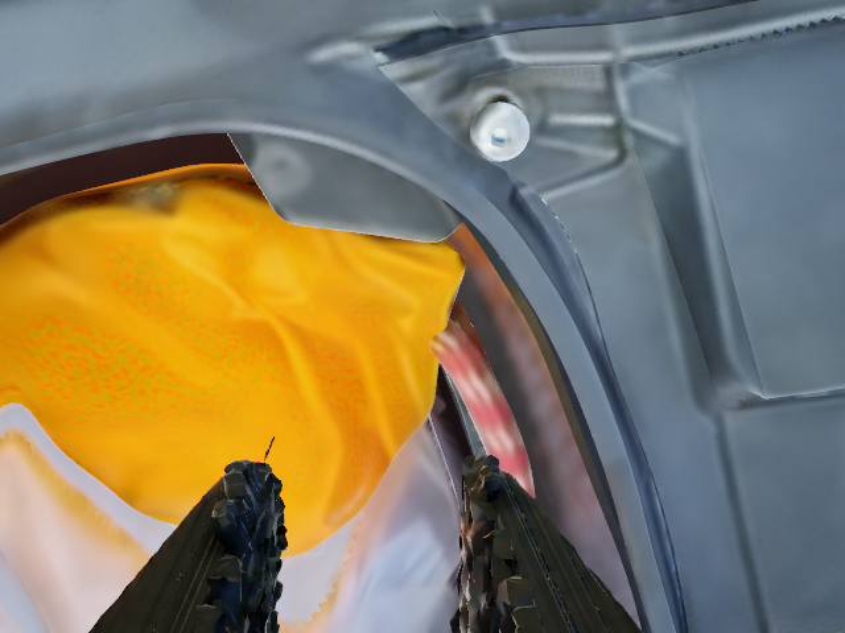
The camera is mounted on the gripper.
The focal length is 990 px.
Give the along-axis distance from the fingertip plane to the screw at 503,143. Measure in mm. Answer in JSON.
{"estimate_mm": 100}
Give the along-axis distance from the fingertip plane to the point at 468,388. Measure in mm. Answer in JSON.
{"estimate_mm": 140}
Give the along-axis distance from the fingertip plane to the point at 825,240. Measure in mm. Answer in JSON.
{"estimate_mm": 95}
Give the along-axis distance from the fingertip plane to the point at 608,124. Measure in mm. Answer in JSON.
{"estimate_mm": 109}
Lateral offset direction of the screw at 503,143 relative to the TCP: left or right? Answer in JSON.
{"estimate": "right"}
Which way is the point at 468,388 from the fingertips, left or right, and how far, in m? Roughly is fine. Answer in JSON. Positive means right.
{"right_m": 0.02}
